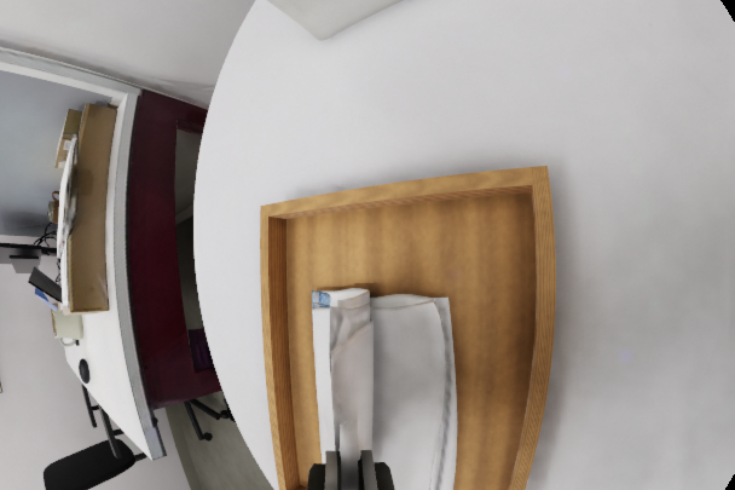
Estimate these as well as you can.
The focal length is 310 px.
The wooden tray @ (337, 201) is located 5in from the end effector's fingertips.
